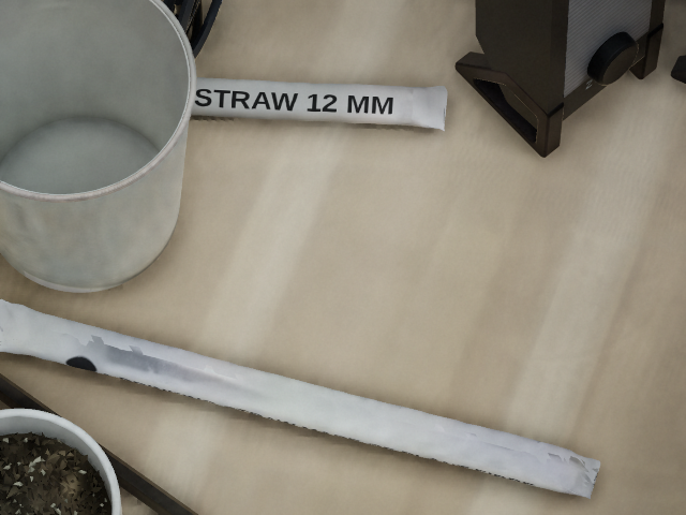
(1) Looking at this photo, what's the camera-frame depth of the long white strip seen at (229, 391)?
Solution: about 100.2 cm
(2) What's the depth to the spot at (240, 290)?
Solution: about 103.8 cm
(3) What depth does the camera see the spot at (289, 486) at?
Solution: about 100.6 cm
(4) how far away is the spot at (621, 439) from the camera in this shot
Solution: about 101.8 cm
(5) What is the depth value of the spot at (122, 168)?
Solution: about 105.4 cm
